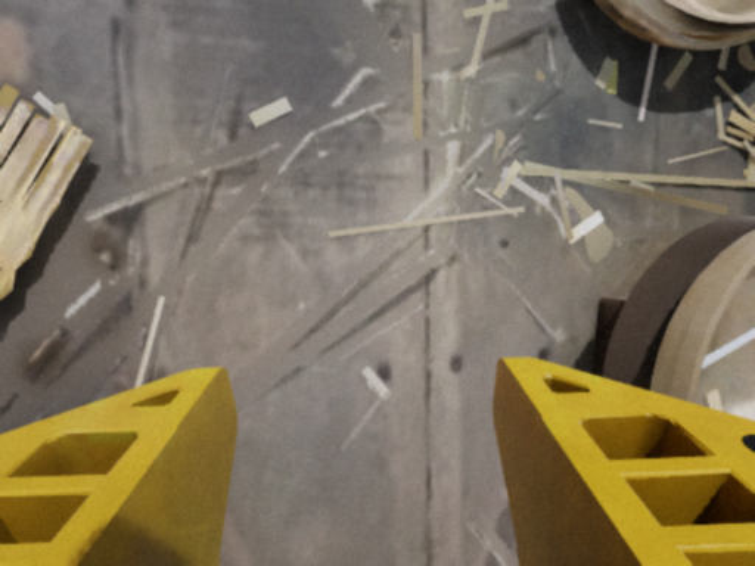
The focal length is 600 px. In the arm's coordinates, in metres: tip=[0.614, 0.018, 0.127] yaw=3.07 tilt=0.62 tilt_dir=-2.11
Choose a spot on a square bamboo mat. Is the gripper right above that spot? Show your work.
Square bamboo mat: at (39, 137)
Spot straight below the gripper: (247, 291)
Gap right in the image ≈ -0.074 m
Gap up in the image ≈ 0.063 m
Image right, in the arm's axes = (cos(yaw), sin(yaw)) = (cos(3.07), sin(3.07)) = (-0.997, 0.072)
Image up, in the arm's axes = (-sin(yaw), cos(yaw)) = (-0.072, -0.997)
Move = gap right * image right + gap up * image up = -0.074 * (-0.997, 0.072) + 0.063 * (-0.072, -0.997) = (0.069, -0.068) m
Goal = tip + move = (0.614, 0.018) + (0.069, -0.068) = (0.683, -0.050) m
Distance to move = sqrt(0.069^2 + (-0.068)^2) = 0.097 m
Lined up (within 0.02 m)? 0.097 >= 0.02, so no
